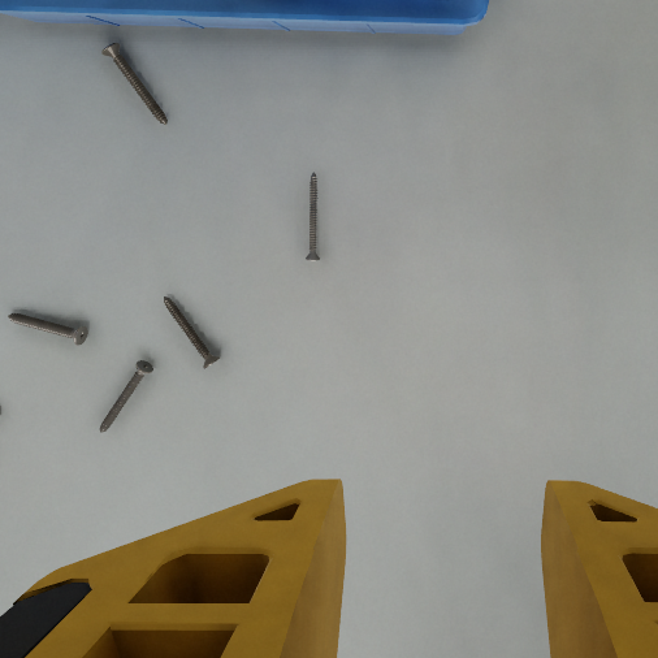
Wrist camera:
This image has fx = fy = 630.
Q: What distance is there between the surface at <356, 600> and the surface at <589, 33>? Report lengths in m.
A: 0.229 m.
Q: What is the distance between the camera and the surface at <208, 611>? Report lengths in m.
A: 0.060 m.
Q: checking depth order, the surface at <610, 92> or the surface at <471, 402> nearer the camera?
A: The surface at <610, 92>.
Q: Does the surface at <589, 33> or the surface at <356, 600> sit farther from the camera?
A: The surface at <356, 600>.
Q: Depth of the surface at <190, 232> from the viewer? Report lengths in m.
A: 0.232 m.
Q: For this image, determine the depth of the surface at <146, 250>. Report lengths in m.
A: 0.238 m.
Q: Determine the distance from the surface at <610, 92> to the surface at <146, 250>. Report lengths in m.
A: 0.169 m.
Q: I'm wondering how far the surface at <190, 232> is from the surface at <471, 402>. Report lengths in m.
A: 0.118 m.
